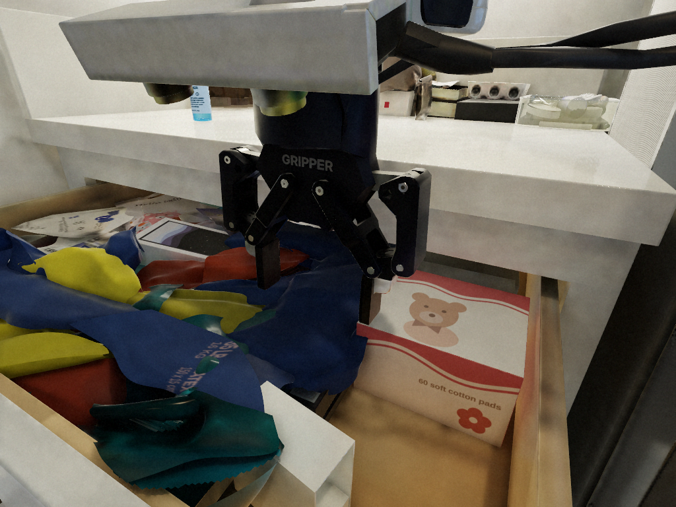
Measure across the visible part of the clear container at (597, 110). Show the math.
Actual size ≈ 4.6 cm
Edges: (566, 129), (567, 99)
Size in the image = sqrt((567 - 566)^2 + (129 - 99)^2) = 30 px
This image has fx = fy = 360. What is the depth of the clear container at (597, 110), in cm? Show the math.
Distance = focal length * actual size / size in the image = 360 * 4.6 / 30 = 55.2 cm
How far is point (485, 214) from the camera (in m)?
0.302
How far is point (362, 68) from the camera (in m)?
0.096
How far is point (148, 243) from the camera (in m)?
0.430
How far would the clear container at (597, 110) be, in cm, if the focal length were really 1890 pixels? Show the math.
Distance = focal length * actual size / size in the image = 1890 * 4.6 / 30 = 289.8 cm
